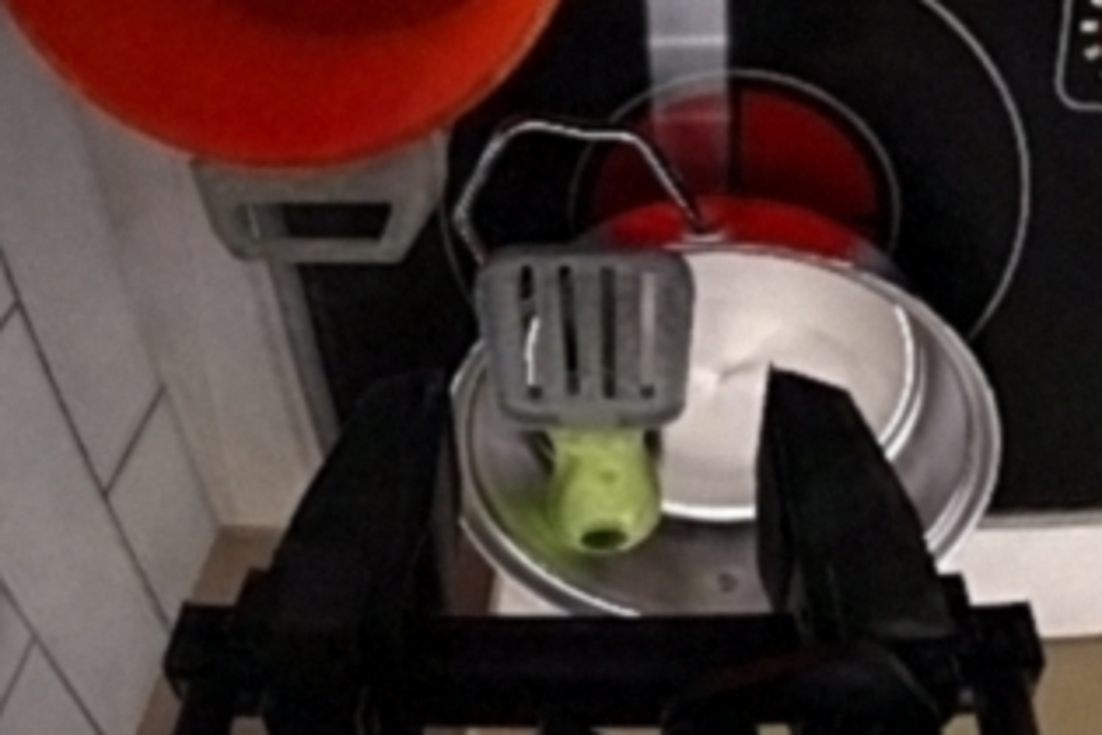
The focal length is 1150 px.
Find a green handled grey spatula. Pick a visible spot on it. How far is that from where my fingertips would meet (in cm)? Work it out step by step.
Where the fingertips would meet: pixel (608, 420), depth ≈ 16.0 cm
Green handled grey spatula: pixel (603, 460), depth ≈ 20.3 cm
Forward = object depth - fingertip depth = 20.3 - 16.0 = 4.3 cm
Right of the fingertips ≈ -0.1 cm
Down from the fingertips ≈ 1.0 cm
Total distance = √(forward² + right² + down²) = √(4.3² + (-0.1)² + 1.0²) = 4.4 cm
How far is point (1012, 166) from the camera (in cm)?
19.2
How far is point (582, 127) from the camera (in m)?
0.166
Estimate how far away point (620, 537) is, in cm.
22.7
